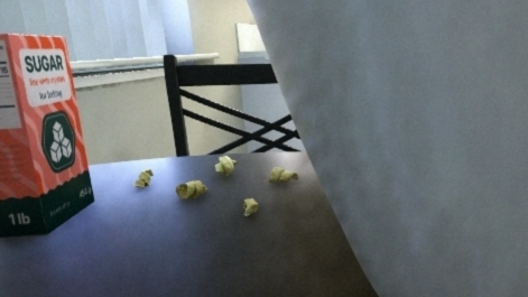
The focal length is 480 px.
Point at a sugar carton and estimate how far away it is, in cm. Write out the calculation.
Position in the image: (42, 182)
Endpoints: (9, 33), (45, 235)
Apparent size = sqrt((45 - 9)^2 + (235 - 33)^2) = 205 px
Physical size ≈ 16.5 cm
Distance = focal length * physical size / apparent size = 480 * 16.5 / 205 = 38.6 cm
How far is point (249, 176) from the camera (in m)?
0.57
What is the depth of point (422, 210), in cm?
13.8
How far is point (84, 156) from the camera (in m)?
0.49
